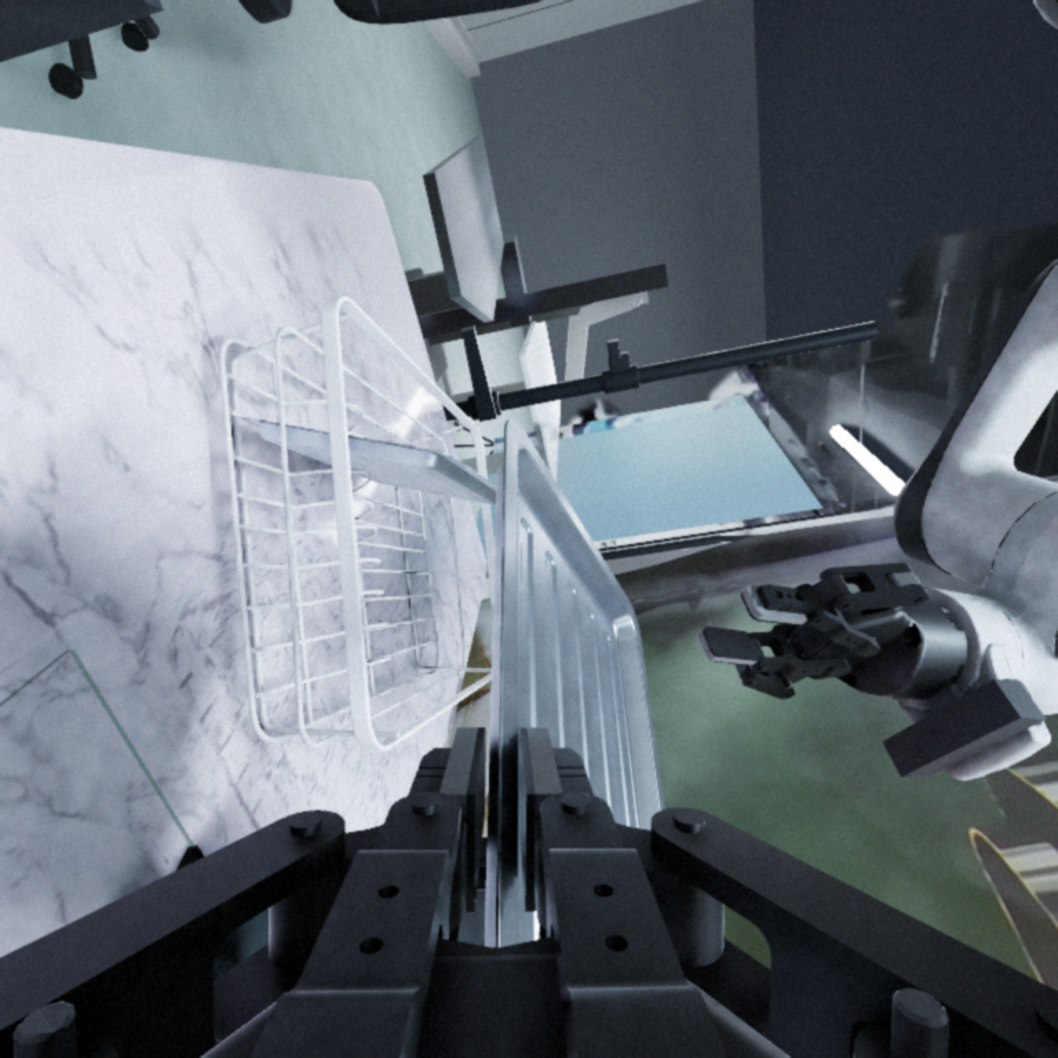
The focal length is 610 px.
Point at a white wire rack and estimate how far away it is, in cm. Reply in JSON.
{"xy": [354, 615], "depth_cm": 37.0}
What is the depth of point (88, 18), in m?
0.43
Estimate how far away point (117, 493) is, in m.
0.33
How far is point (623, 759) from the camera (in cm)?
24.8
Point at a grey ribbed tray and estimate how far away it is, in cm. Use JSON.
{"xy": [405, 459], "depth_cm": 40.0}
